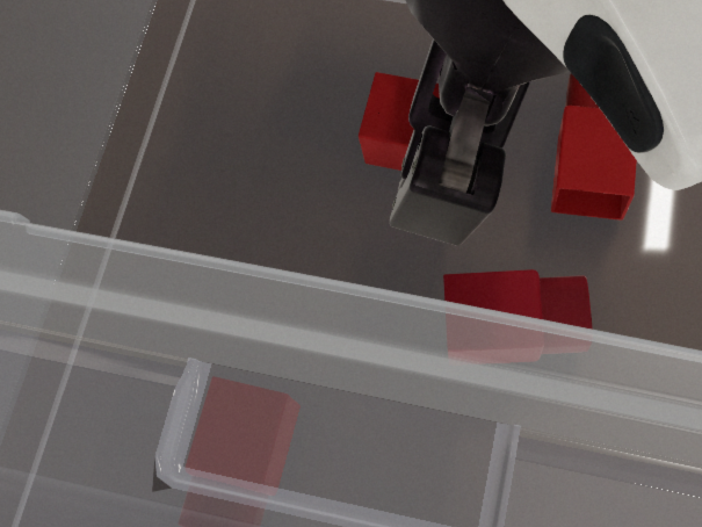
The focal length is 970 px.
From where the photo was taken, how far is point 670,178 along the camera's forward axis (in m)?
0.210

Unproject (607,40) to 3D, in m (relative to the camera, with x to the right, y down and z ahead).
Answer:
(0.055, -0.048, 0.204)

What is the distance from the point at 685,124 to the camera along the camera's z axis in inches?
7.83

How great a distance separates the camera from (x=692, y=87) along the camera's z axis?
19.9 centimetres

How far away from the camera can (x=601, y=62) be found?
21.2 cm

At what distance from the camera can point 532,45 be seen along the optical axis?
0.851 feet

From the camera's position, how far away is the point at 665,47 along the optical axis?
0.646 ft

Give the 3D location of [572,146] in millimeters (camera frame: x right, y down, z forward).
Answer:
(92, -49, 398)

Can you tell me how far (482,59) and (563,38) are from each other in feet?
0.193

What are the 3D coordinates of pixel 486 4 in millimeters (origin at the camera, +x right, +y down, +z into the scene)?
(35, -67, 247)

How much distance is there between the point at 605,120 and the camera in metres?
0.400

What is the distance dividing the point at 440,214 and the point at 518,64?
0.195 feet

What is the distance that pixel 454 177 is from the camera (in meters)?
0.292

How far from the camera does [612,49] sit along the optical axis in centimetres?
20.5

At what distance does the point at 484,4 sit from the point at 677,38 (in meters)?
0.064

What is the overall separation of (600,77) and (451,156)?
3.33 inches
